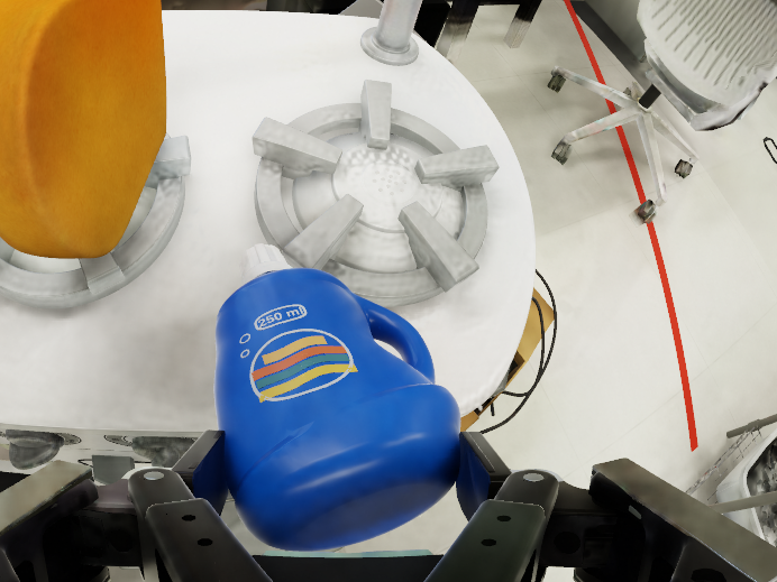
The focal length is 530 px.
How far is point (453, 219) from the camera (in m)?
0.290
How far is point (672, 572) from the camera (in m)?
0.070
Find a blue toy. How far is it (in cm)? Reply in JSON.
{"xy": [304, 481], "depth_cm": 12.3}
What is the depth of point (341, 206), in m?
0.263
